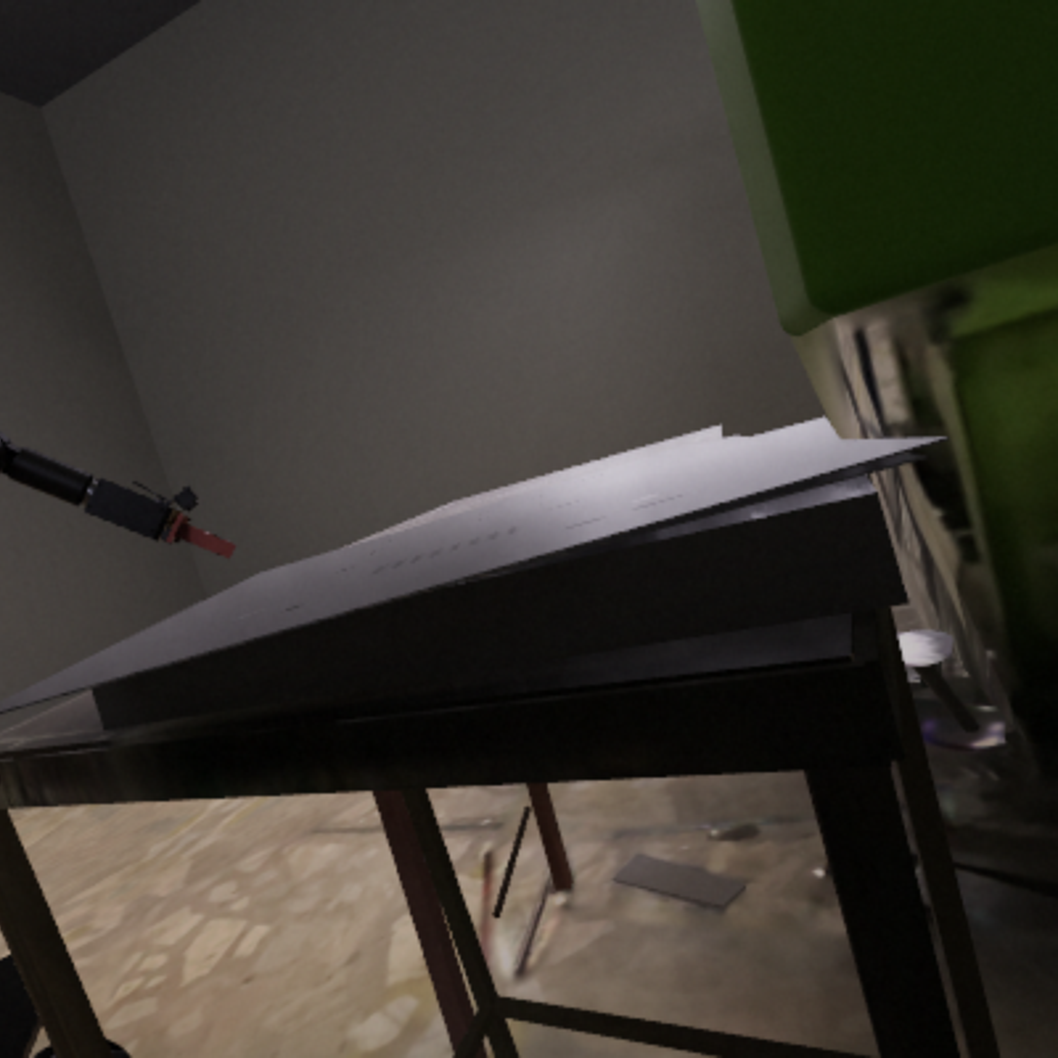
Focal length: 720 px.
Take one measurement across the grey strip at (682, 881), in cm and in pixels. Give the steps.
Actual size ≈ 17.7 cm
Edges: (624, 867), (737, 895)
Size in the image = √((737 - 624)² + (895 - 867)²) = 116 px
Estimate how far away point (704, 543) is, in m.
0.18
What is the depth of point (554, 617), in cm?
20.3
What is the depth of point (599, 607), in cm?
19.7
